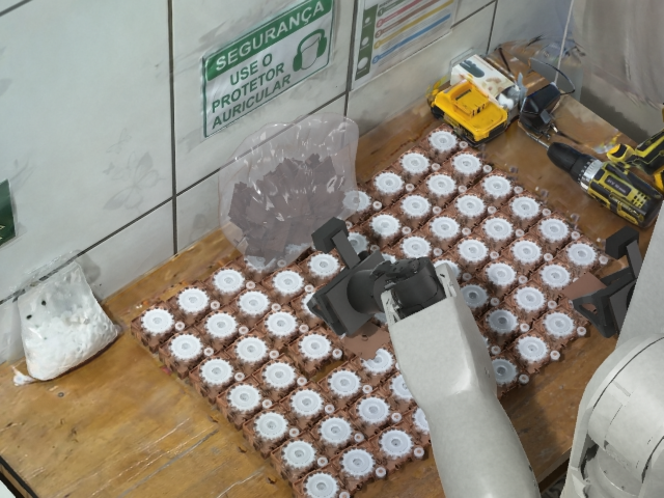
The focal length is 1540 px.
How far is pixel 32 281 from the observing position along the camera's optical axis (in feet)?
6.59

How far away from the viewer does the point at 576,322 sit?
2154 millimetres

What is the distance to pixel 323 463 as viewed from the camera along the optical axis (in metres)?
1.97

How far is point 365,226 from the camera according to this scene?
224.9cm

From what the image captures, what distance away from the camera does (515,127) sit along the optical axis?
2429 millimetres

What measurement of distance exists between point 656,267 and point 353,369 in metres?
0.64

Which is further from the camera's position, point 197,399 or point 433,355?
point 197,399

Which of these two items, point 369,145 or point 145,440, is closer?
point 145,440

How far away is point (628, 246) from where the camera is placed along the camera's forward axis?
2032 millimetres

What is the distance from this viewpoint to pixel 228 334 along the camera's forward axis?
209.8 cm

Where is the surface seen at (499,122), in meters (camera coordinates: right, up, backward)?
(0.261, 0.196, -2.398)

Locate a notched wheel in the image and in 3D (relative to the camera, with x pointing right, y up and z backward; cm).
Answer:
[529, 352], at (27.0, -14.1, -210.6)

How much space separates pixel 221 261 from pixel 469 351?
527 millimetres

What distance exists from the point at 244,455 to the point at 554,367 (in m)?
0.45

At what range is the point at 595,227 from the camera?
229.9 cm

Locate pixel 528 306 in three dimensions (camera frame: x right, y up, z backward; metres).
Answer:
(0.275, -0.081, -2.157)

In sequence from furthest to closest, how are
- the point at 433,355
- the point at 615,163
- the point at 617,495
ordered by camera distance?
1. the point at 615,163
2. the point at 433,355
3. the point at 617,495

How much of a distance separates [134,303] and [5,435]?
270mm
